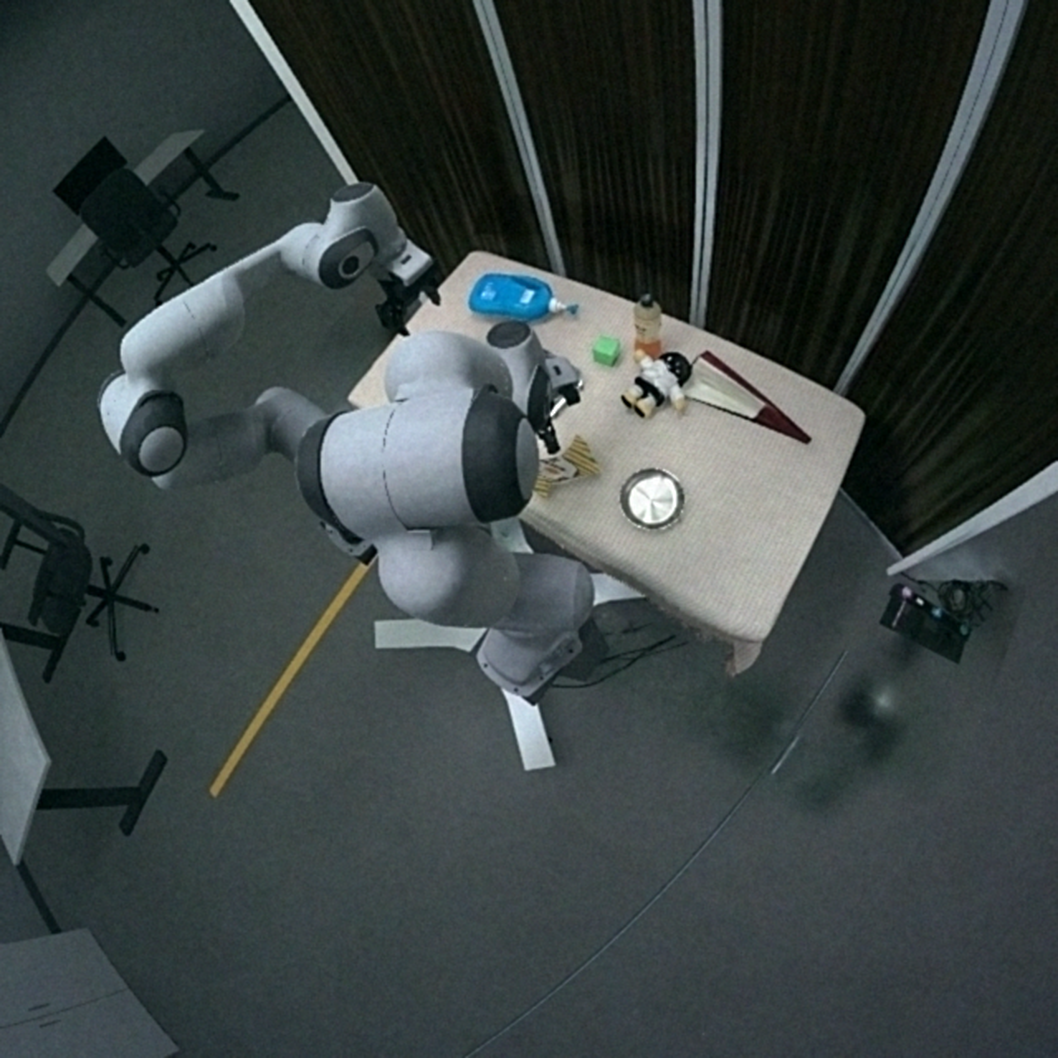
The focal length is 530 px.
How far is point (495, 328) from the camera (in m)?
0.775
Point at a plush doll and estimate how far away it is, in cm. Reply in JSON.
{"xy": [667, 376], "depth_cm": 111.3}
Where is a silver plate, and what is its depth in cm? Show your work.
Position in the image: (660, 508)
Edge pixels: (620, 499), (686, 499)
Size in the image = 686 - 620 = 66 px
True size ≈ 14.0 cm
Distance = focal length * true size / size in the image = 530 * 14.0 / 66 = 112.4 cm
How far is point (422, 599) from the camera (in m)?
0.448
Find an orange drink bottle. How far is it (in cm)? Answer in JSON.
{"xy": [642, 323], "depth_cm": 107.4}
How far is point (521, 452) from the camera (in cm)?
40.0
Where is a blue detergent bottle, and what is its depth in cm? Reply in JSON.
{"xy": [509, 300], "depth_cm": 126.6}
